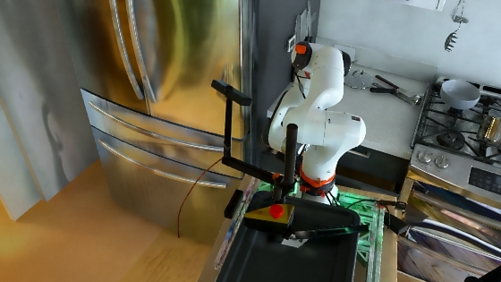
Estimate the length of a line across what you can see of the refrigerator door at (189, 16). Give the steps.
Actual size ≈ 46.5 cm
Edge pixels: (128, 16), (251, 16)
Apparent size = 251 − 128 = 123 px
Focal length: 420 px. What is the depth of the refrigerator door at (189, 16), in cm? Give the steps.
Depth = focal length × actual size / apparent size = 420 × 46.5 / 123 = 158.8 cm
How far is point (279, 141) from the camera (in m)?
1.71
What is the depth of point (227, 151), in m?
1.28
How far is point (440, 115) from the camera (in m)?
2.06
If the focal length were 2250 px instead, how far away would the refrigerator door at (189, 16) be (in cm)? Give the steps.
Depth = focal length × actual size / apparent size = 2250 × 46.5 / 123 = 850.6 cm
